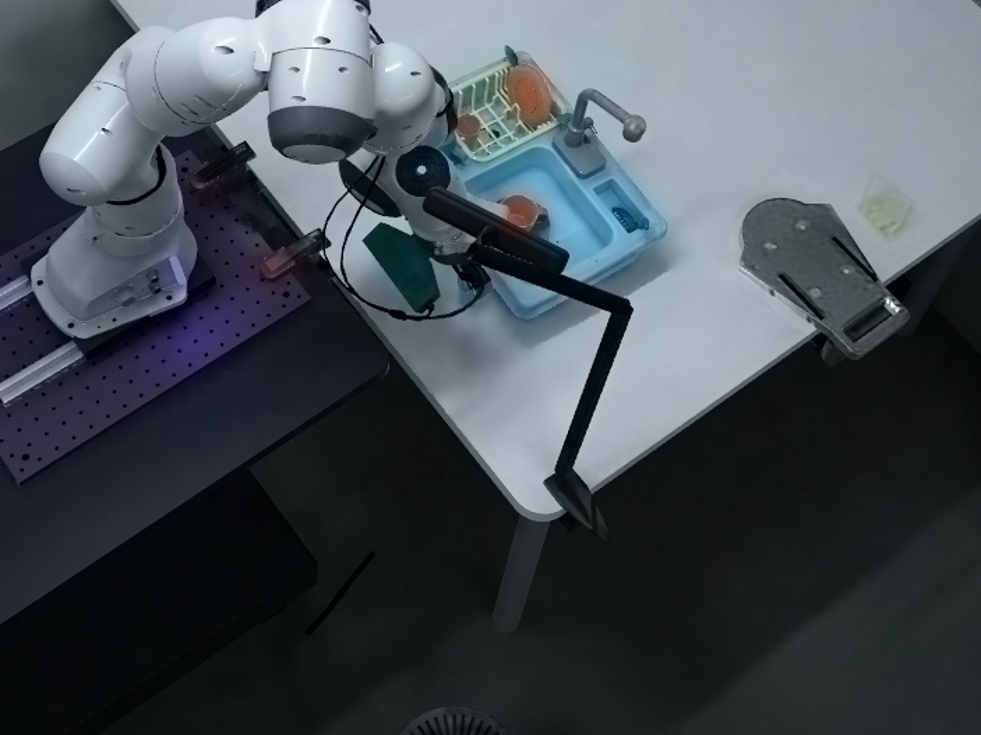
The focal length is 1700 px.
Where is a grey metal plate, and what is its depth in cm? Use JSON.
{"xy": [797, 239], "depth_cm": 260.1}
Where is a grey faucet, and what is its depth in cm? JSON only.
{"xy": [579, 156], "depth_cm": 254.2}
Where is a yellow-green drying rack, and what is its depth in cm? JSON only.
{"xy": [549, 124], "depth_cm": 258.1}
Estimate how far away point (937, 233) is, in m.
2.652
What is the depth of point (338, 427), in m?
3.184
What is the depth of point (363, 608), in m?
2.984
